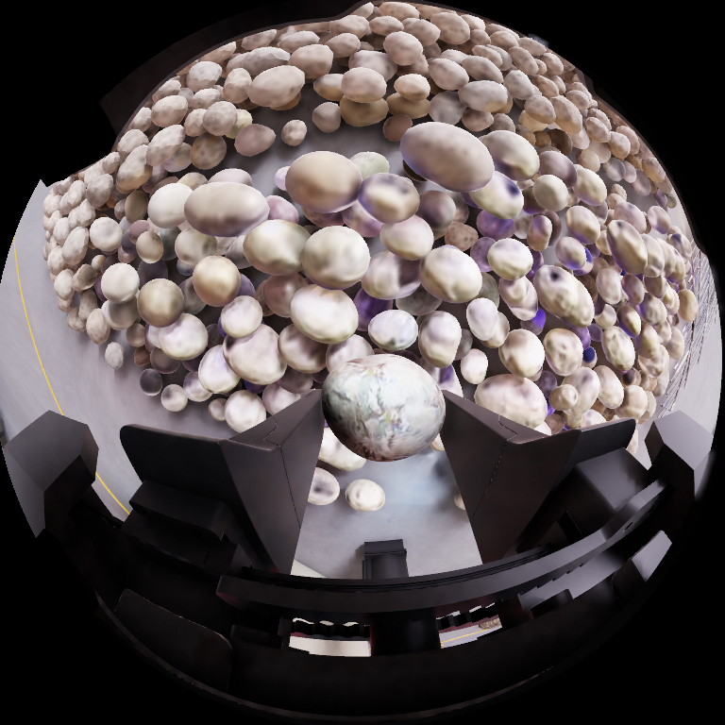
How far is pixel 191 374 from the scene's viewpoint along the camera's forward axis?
0.237 meters

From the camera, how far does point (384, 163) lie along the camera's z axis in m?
0.181

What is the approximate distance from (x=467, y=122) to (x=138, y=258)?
41.9 cm

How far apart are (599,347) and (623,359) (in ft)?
0.221

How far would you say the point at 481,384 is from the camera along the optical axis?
248 mm

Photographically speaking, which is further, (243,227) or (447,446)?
(243,227)

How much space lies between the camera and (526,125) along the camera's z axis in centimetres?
15.9

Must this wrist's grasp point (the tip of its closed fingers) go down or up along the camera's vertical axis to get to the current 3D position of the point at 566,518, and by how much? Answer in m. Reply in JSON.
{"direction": "down", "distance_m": 0.018}

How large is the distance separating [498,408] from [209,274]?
0.277 m

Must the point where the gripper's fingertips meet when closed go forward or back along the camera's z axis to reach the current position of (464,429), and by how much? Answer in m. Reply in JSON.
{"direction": "back", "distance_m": 0.030}

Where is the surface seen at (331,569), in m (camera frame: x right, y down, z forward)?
(-0.058, 0.389, 0.367)

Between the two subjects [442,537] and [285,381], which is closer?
[285,381]

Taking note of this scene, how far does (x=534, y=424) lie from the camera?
0.215 metres

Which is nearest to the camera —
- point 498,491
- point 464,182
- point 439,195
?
point 498,491

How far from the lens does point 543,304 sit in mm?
207

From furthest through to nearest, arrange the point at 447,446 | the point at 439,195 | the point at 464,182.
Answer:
the point at 439,195 → the point at 464,182 → the point at 447,446

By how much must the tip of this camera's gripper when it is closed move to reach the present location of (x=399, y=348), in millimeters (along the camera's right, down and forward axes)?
(23, -27, 85)

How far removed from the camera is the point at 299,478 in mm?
70

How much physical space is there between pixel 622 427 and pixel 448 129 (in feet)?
0.563

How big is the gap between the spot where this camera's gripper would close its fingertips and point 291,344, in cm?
11.0

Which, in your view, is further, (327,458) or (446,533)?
(446,533)

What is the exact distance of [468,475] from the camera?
75 mm

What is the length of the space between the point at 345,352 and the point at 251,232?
4.46 inches

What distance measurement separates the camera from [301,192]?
0.131 m

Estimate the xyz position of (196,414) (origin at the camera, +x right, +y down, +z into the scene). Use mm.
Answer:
(-213, 67, 276)

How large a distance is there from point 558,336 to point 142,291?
39.6 cm

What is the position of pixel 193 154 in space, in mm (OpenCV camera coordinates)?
(-177, -218, 161)
